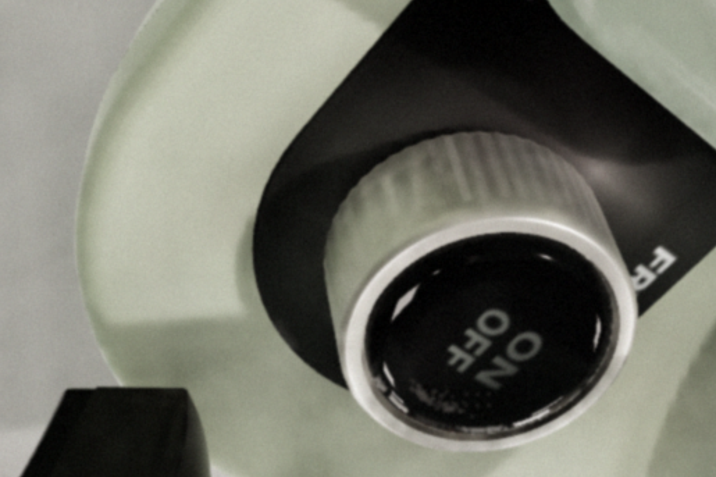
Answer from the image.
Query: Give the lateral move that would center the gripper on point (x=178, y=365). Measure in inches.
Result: left by 1.3
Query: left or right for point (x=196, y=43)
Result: left
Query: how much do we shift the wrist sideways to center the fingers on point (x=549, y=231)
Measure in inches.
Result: right by 0.3
